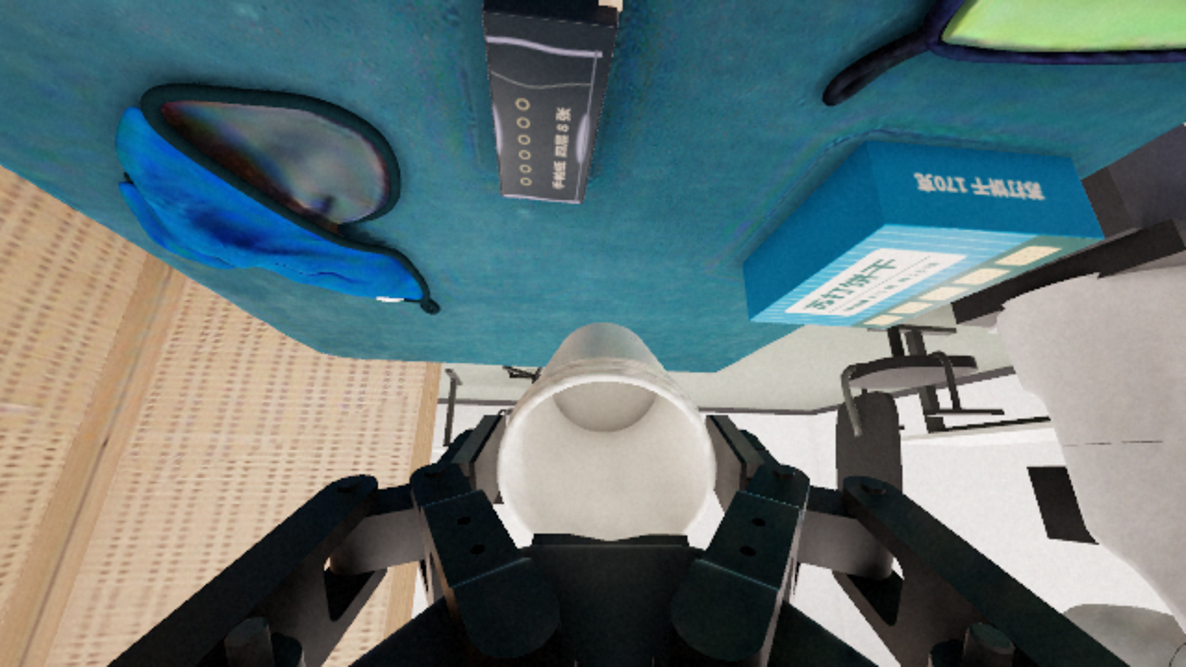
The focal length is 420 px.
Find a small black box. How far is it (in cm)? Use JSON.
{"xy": [566, 52], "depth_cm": 17.2}
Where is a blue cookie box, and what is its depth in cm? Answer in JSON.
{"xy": [883, 206], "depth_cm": 23.4}
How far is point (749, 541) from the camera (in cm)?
7.3
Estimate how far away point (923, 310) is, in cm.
34.8
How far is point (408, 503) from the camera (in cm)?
10.2
